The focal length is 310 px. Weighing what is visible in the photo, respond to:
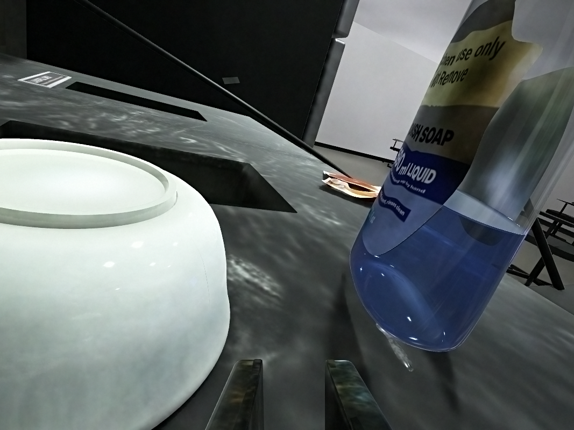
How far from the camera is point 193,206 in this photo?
0.104 m

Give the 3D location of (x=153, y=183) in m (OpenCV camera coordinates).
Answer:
(-0.047, -0.011, 0.110)

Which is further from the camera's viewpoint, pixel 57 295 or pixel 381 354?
pixel 381 354

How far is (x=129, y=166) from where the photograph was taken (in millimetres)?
118

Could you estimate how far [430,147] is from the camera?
0.141m

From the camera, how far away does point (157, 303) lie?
0.250 ft

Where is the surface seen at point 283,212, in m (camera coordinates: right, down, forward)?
(-0.003, -0.002, 0.264)

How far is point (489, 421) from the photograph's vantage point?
119 mm

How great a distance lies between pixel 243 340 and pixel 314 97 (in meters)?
1.041

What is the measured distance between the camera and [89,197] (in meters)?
0.087

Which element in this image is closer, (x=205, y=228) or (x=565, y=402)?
(x=205, y=228)

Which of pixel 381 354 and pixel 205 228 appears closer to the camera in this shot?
pixel 205 228

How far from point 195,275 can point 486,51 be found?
135 mm

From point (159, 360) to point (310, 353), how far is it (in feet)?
0.212

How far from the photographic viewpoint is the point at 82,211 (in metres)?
0.074

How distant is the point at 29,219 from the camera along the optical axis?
68 millimetres

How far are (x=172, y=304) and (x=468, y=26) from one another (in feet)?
0.546
